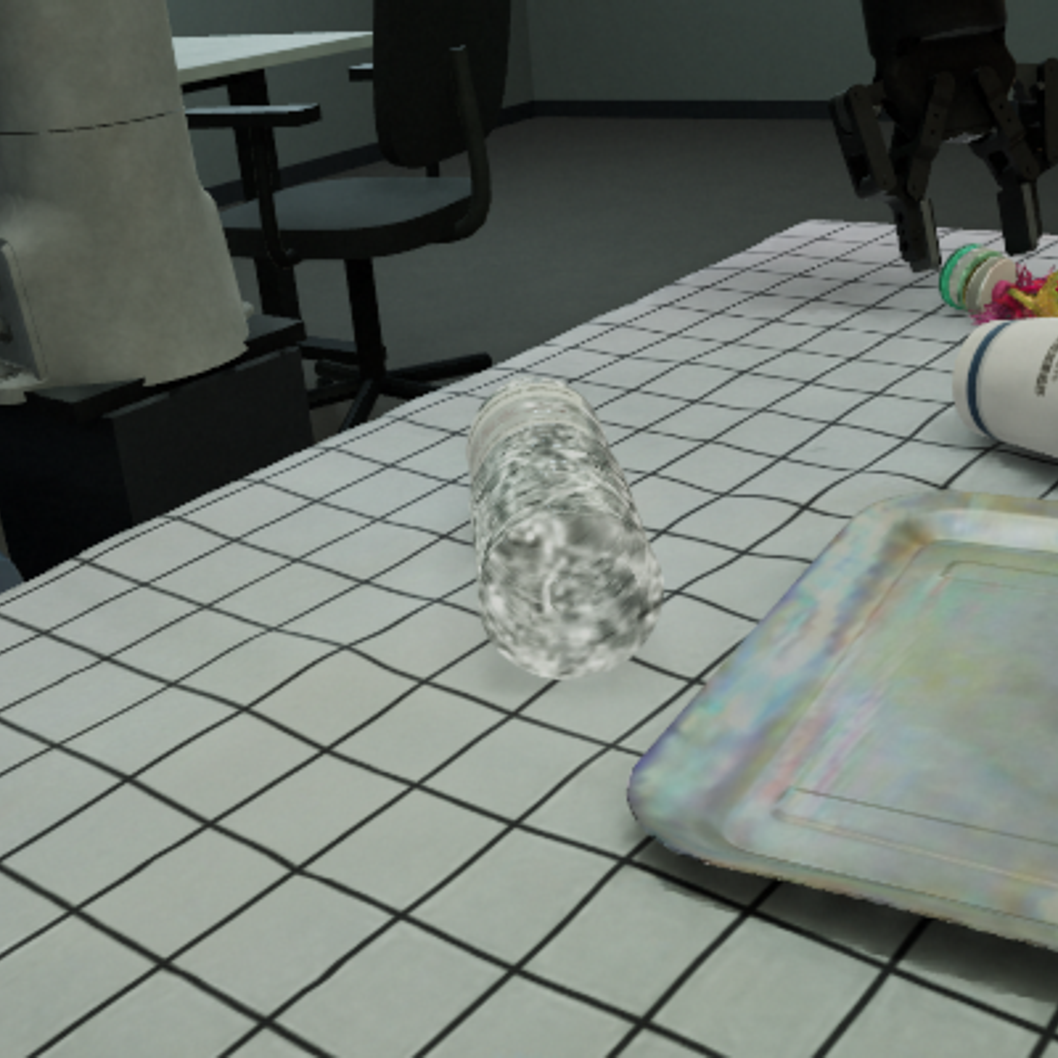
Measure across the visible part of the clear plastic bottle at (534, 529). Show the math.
Real size ≈ 5.9 cm
Edges: (471, 535), (639, 520)
Apparent size = √((639 - 471)² + (535 - 520)²) = 169 px
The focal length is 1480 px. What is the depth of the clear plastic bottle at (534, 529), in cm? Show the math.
Depth = focal length × real size / apparent size = 1480 × 5.9 / 169 = 51.7 cm
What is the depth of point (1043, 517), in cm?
54.8
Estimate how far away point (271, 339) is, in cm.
89.2
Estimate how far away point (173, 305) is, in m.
0.829
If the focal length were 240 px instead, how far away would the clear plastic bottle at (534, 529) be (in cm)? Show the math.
Depth = focal length × real size / apparent size = 240 × 5.9 / 169 = 8.4 cm
